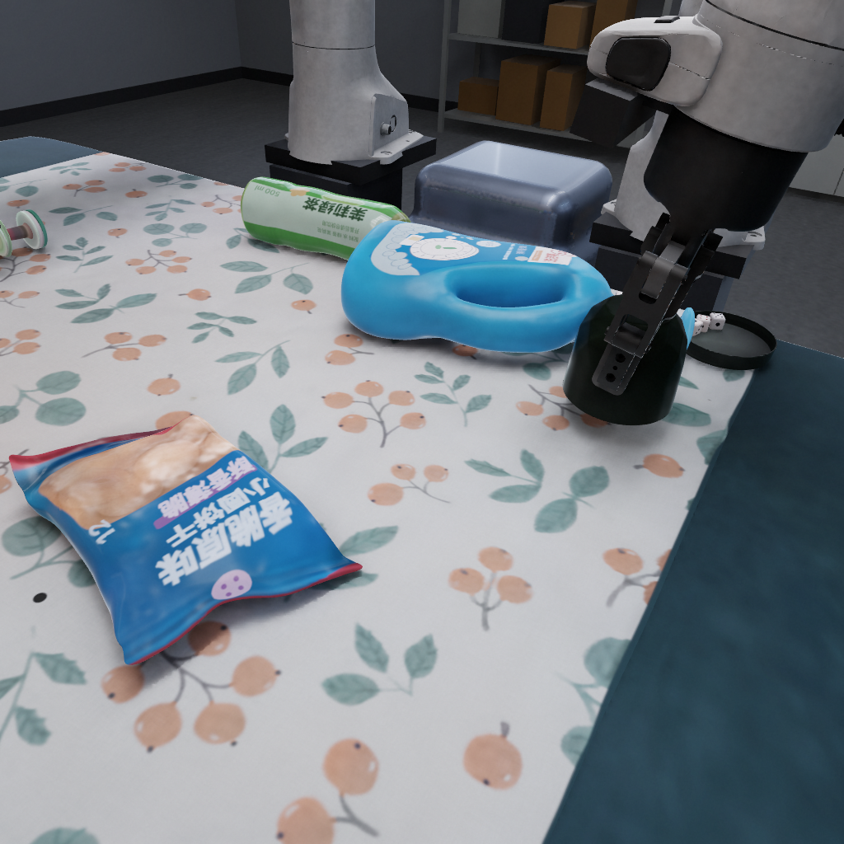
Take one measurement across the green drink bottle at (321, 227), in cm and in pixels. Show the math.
Actual size ≈ 6.3 cm
Endpoints: (316, 252), (330, 192)
Size in pixels = sqrt((330 - 316)^2 + (252 - 192)^2) = 62 px
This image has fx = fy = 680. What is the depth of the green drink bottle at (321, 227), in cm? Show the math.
Distance from the camera = focal length * actual size / size in pixels = 680 * 6.3 / 62 = 69.1 cm
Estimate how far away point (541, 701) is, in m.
0.324
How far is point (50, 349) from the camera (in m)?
0.555
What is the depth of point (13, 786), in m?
0.281
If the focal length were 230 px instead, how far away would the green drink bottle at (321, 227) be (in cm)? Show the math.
Distance from the camera = focal length * actual size / size in pixels = 230 * 6.3 / 62 = 23.4 cm
